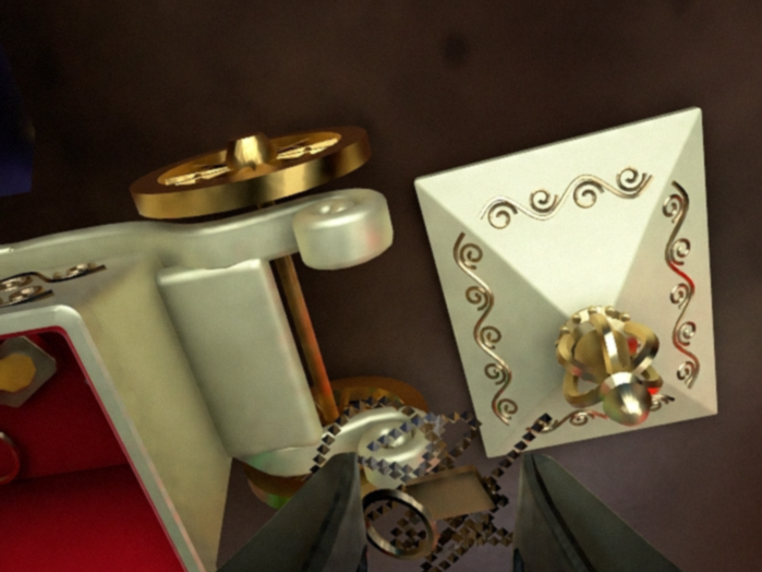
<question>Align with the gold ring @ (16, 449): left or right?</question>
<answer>left</answer>
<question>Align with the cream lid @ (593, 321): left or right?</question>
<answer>right</answer>
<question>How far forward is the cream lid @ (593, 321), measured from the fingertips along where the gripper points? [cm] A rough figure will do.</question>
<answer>7 cm</answer>
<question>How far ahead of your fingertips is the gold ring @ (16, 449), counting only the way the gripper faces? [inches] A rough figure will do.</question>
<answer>2 in</answer>
